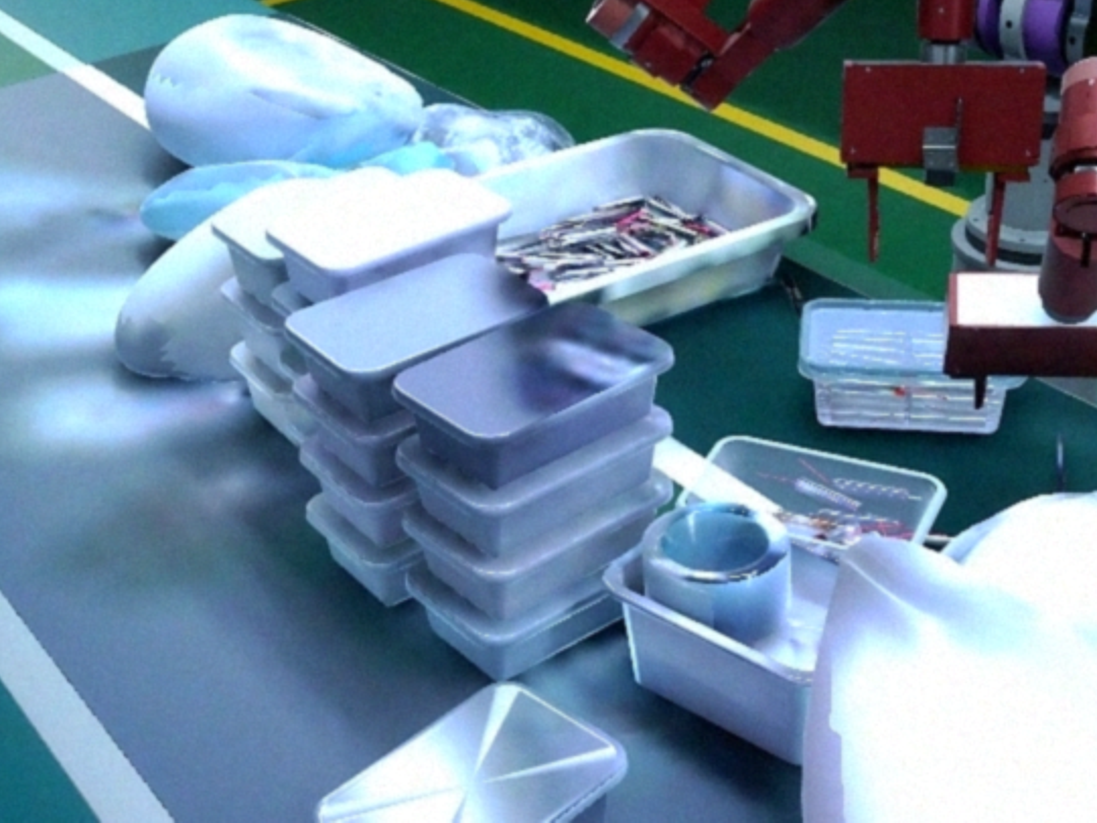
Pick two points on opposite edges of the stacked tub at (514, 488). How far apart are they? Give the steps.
Real span ≈ 16.2 cm
Edges: (421, 500), (650, 471)
Span in pixels = √((650 − 421)² + (500 − 471)²) = 231 px
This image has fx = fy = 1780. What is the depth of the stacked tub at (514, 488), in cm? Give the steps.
Distance from the camera = focal length × real span / span in pixels = 1780 × 16.2 / 231 = 124.8 cm
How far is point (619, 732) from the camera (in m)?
1.185
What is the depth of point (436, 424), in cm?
115.5
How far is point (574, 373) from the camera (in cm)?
118.7
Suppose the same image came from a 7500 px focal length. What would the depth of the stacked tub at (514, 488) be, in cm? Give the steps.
Distance from the camera = focal length × real span / span in pixels = 7500 × 16.2 / 231 = 526.0 cm
